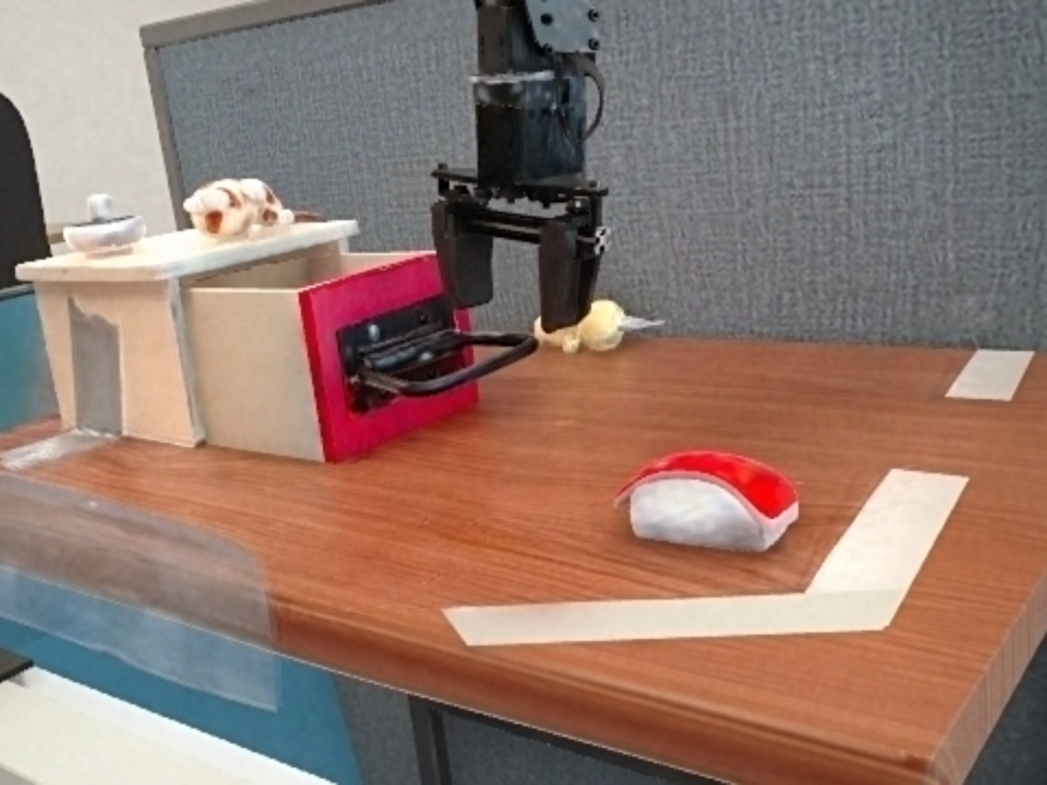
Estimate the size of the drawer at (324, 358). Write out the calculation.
Physical span: about 15.5 cm
Opposite edges: (196, 382), (476, 331)
Span in the image = sqrt((476 - 196)^2 + (382 - 331)^2) = 285 px
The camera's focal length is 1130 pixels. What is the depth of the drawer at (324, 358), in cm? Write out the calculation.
Depth = focal length * physical span / span in the image = 1130 * 15.5 / 285 = 61.5 cm
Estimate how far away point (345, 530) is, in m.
0.474
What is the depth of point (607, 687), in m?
0.332
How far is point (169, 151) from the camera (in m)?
1.003
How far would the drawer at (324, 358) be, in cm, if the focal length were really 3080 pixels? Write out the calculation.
Depth = focal length * physical span / span in the image = 3080 * 15.5 / 285 = 167.5 cm
